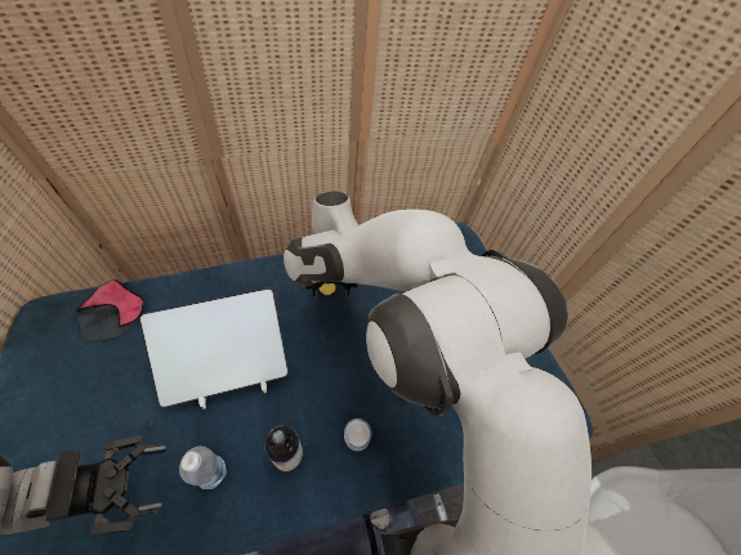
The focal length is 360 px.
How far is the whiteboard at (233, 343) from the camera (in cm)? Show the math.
Real span ≈ 30.1 cm
Edges: (148, 361), (282, 334)
Span in the image = √((282 - 148)² + (361 - 334)²) = 137 px
Distance from the camera = focal length · real span / span in the image = 360 · 30.1 / 137 = 79.1 cm
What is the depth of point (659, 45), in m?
0.747
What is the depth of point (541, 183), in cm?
112.7
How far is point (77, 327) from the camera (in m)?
0.968
